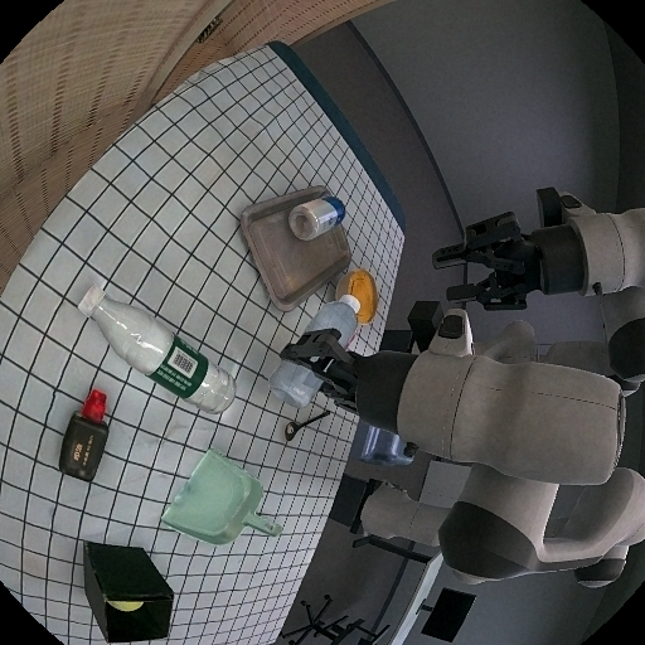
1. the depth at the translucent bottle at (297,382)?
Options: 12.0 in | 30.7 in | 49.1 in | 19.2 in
12.0 in
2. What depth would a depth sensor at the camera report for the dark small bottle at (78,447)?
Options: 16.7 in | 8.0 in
8.0 in
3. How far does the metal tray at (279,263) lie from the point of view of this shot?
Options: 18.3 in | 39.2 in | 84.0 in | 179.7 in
18.3 in
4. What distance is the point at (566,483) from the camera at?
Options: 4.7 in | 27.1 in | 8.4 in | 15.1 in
4.7 in
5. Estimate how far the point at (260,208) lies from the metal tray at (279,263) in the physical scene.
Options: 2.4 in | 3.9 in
3.9 in
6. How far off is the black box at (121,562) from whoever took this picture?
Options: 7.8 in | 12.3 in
7.8 in
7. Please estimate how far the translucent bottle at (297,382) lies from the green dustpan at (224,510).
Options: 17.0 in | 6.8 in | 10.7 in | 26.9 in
10.7 in
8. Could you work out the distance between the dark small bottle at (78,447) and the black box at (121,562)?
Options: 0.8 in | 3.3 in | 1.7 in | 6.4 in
6.4 in
